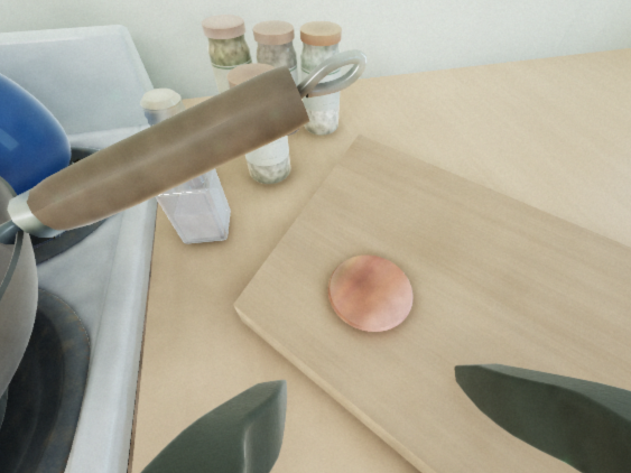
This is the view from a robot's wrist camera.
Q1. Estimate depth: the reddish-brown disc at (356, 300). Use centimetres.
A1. The reddish-brown disc at (356, 300) sits about 20 centimetres away.

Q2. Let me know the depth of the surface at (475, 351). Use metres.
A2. Somewhere near 0.19 metres.

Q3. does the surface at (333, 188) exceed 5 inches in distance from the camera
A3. yes

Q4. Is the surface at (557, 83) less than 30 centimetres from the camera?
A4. no

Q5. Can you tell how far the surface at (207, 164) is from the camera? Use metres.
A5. 0.15 metres.

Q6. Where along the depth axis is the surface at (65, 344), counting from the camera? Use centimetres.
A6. The surface at (65, 344) sits about 22 centimetres away.

